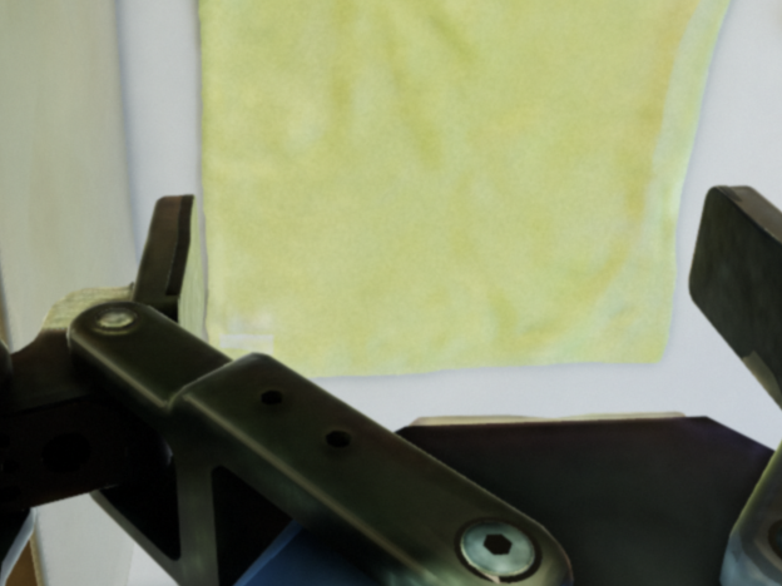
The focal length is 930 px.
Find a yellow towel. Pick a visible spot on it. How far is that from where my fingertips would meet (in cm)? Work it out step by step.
Where the fingertips would meet: pixel (437, 208), depth ≈ 17.0 cm
Yellow towel: pixel (461, 160), depth ≈ 57.5 cm
Forward = object depth - fingertip depth = 57.5 - 17.0 = 40.5 cm
Right of the fingertips ≈ 8.4 cm
Down from the fingertips ≈ -4.0 cm
Total distance = sqrt(forward^2 + right^2 + down^2) = sqrt(40.5^2 + 8.4^2 + (-4.0)^2) = 41.6 cm
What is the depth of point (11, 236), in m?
0.339
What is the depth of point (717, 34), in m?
0.546
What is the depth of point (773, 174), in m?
0.588
